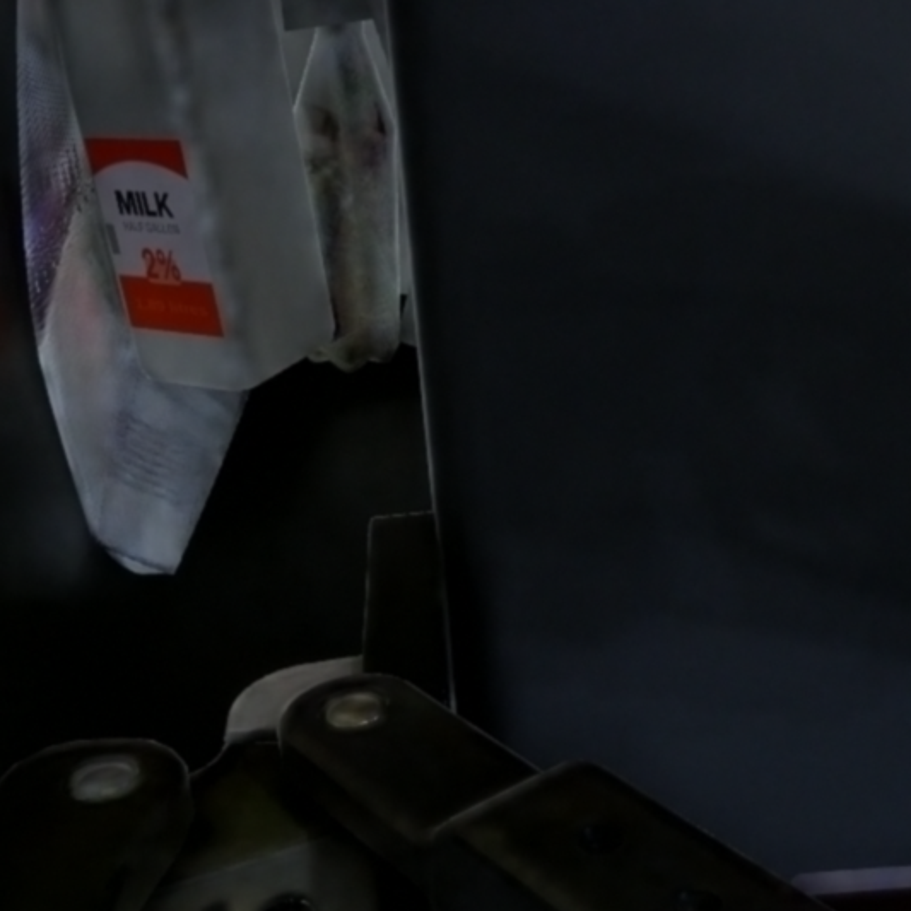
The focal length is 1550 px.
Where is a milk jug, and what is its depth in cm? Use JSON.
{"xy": [209, 105], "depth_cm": 74.7}
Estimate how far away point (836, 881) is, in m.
0.100
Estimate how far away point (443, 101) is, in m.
0.148
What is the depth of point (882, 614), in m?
0.149
